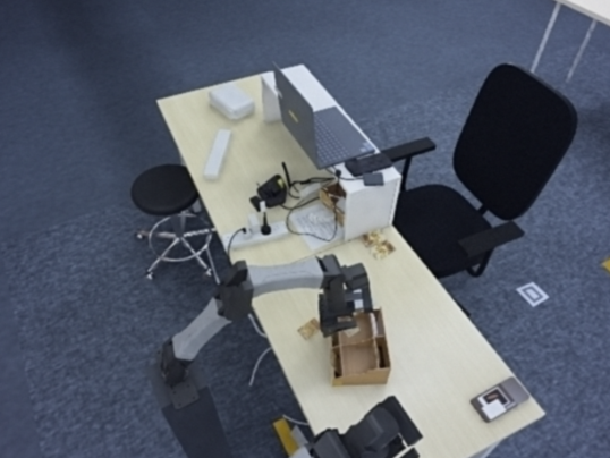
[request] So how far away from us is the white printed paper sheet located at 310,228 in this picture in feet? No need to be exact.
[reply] approx. 6 ft
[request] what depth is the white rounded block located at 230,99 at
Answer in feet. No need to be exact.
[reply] approx. 7 ft
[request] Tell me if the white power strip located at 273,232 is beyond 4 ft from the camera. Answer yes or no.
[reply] yes
